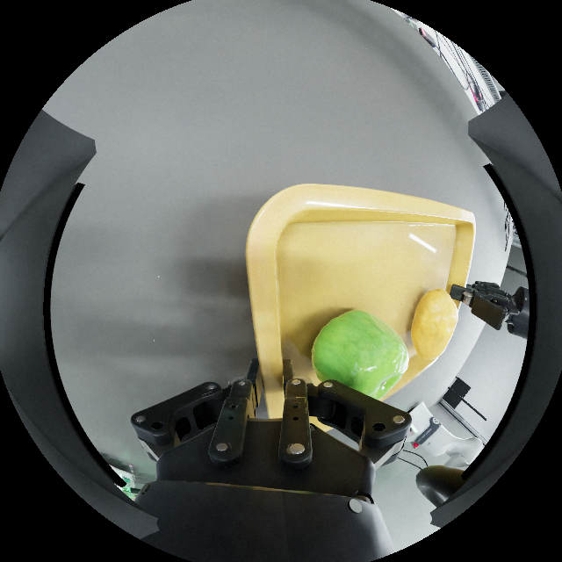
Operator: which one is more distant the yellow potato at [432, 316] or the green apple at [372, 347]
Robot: The yellow potato
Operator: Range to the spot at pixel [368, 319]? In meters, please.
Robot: About 0.142m
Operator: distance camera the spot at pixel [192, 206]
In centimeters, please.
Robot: About 13.8cm
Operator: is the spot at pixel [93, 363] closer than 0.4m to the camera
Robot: Yes
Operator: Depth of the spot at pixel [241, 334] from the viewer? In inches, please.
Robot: About 7.6in
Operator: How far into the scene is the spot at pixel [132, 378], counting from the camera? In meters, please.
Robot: About 0.166m
